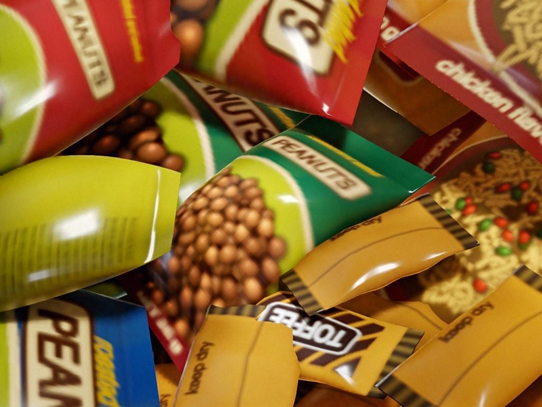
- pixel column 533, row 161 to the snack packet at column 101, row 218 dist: 0.123 meters.
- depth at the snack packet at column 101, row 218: 0.334 meters.
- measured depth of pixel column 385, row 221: 0.356 meters.
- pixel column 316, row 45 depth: 0.363 meters.
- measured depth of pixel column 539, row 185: 0.373 meters.
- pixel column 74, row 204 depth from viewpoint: 0.334 meters.
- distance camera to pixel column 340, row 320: 0.340 meters.
